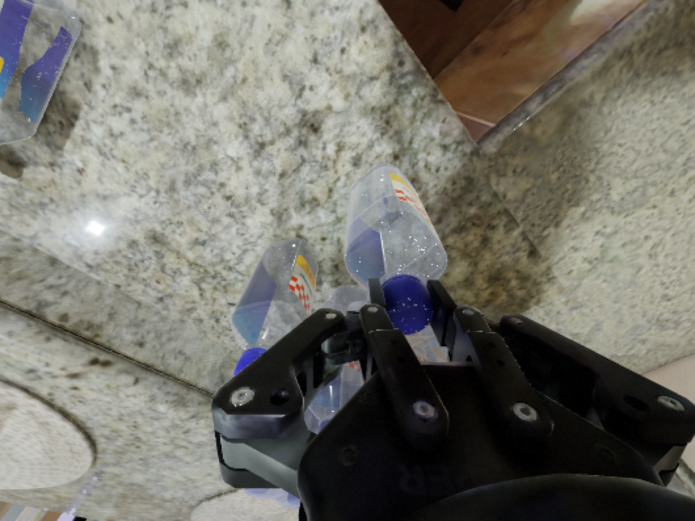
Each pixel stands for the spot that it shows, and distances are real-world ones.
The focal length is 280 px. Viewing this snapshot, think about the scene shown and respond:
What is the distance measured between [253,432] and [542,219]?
38.8 centimetres

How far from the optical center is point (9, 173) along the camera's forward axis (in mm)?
322

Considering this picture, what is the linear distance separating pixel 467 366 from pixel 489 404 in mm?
17

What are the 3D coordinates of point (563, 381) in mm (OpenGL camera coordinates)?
(79, -44, -97)

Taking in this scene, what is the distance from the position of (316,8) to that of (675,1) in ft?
1.02

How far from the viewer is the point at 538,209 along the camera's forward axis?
0.33 metres

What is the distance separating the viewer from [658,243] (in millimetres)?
348

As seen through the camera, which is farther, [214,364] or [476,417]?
[214,364]

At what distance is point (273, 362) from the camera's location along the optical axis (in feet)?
0.29

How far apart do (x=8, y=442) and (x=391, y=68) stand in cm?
67.1

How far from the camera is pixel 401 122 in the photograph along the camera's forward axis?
277 mm

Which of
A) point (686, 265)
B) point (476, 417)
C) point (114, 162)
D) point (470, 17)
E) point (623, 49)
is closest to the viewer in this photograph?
point (476, 417)

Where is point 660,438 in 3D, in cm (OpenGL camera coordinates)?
(8.4, -4.8, -7.1)

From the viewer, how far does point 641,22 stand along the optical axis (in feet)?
0.74

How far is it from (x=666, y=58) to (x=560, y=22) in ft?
0.94

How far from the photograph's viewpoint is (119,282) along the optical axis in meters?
0.41

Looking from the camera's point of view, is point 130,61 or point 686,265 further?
point 686,265

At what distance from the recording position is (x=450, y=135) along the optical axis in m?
0.28

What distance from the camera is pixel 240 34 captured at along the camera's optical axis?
243mm

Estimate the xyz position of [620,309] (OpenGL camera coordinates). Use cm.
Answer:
(43.5, -7.6, -41.5)

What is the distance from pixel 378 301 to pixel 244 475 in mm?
81

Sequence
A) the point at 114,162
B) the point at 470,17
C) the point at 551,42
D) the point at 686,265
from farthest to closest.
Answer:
the point at 470,17
the point at 551,42
the point at 686,265
the point at 114,162

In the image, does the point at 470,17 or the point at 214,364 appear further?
the point at 470,17
